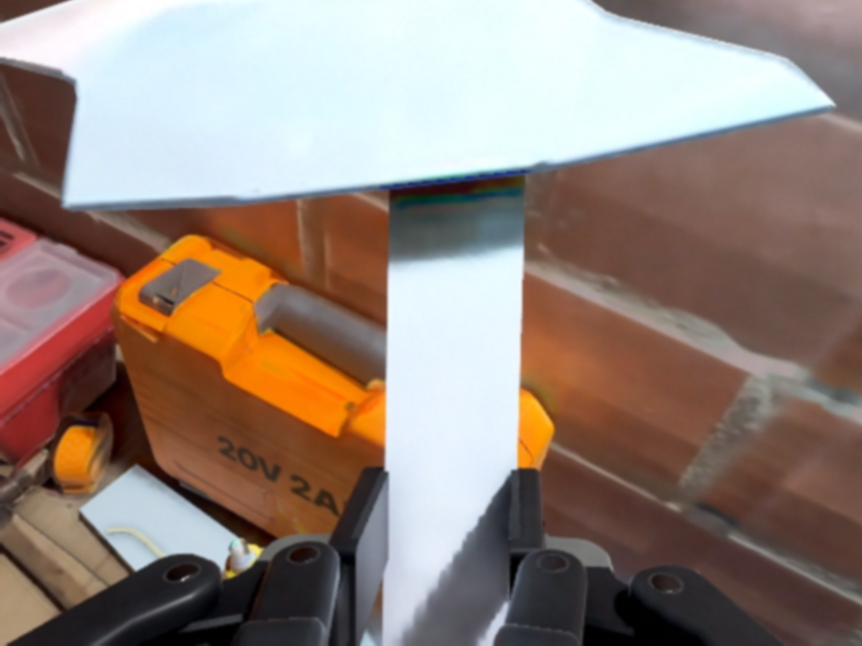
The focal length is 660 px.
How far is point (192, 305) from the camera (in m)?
0.450
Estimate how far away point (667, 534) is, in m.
0.494
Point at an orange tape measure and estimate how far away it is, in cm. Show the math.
Position in the image: (78, 473)
Edge pixels: (80, 413), (80, 493)
Size in pixels = 493 - 413 = 80 px
Physical size ≈ 7.1 cm
Distance from the camera = focal length · physical size / size in pixels = 660 · 7.1 / 80 = 58.6 cm
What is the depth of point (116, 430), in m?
0.649
